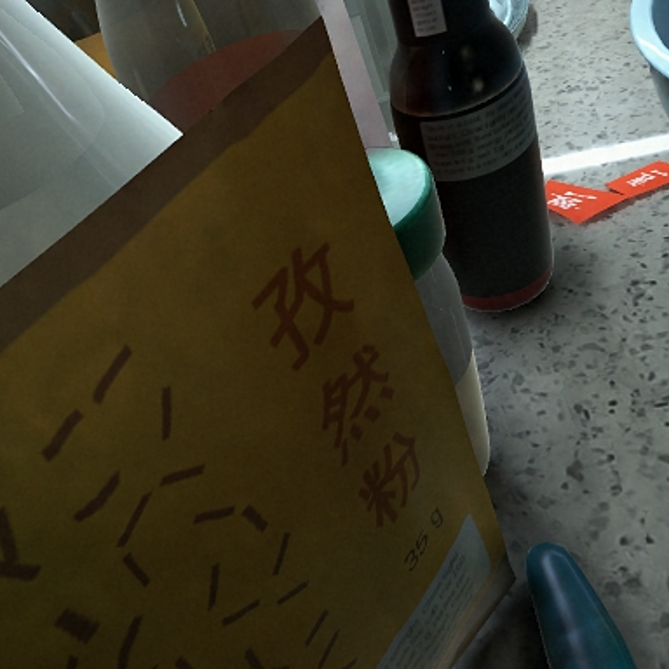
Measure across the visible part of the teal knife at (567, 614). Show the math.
Real size ≈ 1.8 cm
Edges: (538, 627), (600, 600)
Apparent size = √((600 - 538)² + (627 - 600)²) = 68 px
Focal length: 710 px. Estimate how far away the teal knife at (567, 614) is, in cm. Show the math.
Distance = focal length · real size / apparent size = 710 · 1.8 / 68 = 18.8 cm
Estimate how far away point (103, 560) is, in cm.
9.5
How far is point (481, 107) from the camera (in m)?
0.220
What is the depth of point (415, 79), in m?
0.222
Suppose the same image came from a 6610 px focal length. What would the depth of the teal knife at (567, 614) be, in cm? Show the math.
Distance = focal length · real size / apparent size = 6610 · 1.8 / 68 = 175.0 cm
